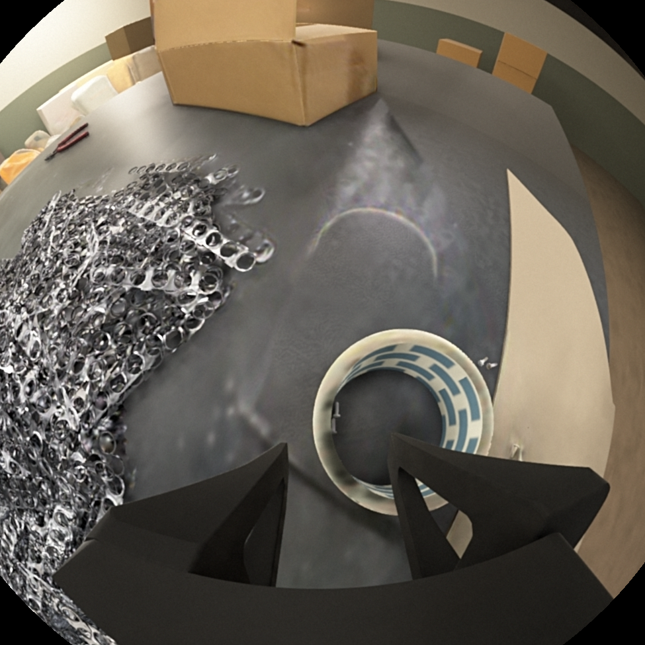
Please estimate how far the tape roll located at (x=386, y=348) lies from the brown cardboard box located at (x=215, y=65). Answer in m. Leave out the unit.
0.454
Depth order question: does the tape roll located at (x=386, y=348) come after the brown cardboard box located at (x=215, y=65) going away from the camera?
No.
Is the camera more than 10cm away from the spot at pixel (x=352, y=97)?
Yes.
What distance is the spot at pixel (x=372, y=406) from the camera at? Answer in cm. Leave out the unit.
17.4
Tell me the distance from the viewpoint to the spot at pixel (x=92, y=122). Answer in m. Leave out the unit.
0.426
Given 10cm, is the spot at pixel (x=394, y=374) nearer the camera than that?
No.
